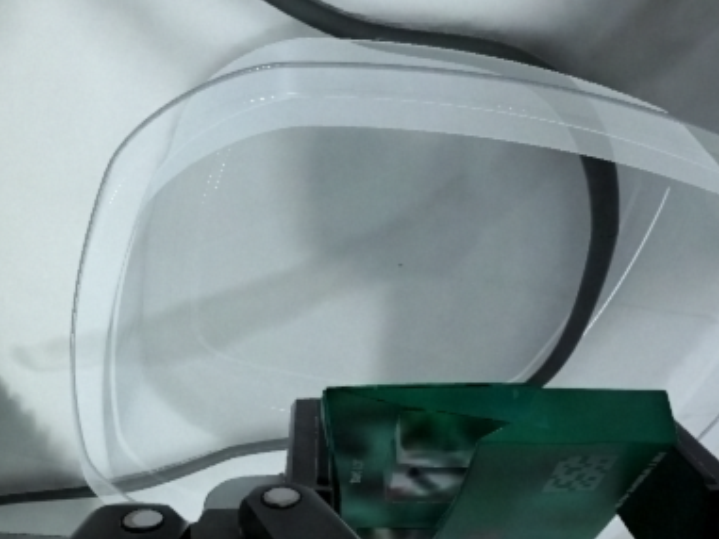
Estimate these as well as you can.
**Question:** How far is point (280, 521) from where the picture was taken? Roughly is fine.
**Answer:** Estimated at 11 cm.

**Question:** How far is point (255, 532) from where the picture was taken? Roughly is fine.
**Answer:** Estimated at 11 cm.

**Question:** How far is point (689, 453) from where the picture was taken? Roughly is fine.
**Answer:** Estimated at 14 cm.

